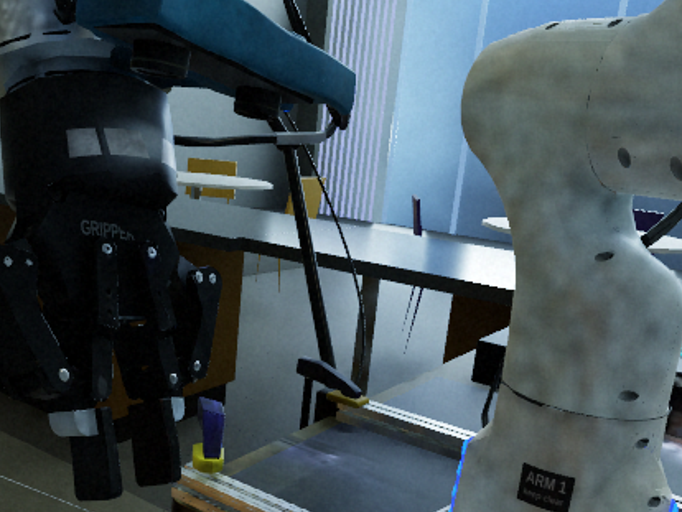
How much further from the camera does the surface at (x=218, y=237) appear to be than the surface at (x=669, y=509)? Give it in centimeters. A rough figure will do. Use a full sentence. In this image, the surface at (x=218, y=237) is behind the surface at (x=669, y=509) by roughly 162 centimeters.
Estimate depth: the surface at (x=580, y=460). Give it in centimeters. A rough figure will do. Use a full sentence. Measured from the camera, the surface at (x=580, y=460) is 49 centimeters away.
How much distance separates the camera from the surface at (x=432, y=453)? Give it in centimeters. A rough figure will do. Use a full sentence. In camera coordinates, the surface at (x=432, y=453) has a depth of 79 centimeters.
What is the distance between the camera and the surface at (x=122, y=256)? Give it in centimeters. A rough figure will do. Use a full sentence. The surface at (x=122, y=256) sits 33 centimeters from the camera.
Please give distance of the surface at (x=152, y=46) from the surface at (x=580, y=460). Give it in centimeters. A rough figure will do. Use a full sentence. The estimated distance from the surface at (x=580, y=460) to the surface at (x=152, y=46) is 37 centimeters.
From the camera, how far is the surface at (x=527, y=470)? Give it in centimeters. A rough figure will do. Use a full sentence. The distance from the camera to the surface at (x=527, y=470) is 51 centimeters.
What's the distance from my viewpoint to the surface at (x=152, y=46)? Give it in centimeters. A rough figure will do. Use a full sentence. The camera sees the surface at (x=152, y=46) at a depth of 27 centimeters.
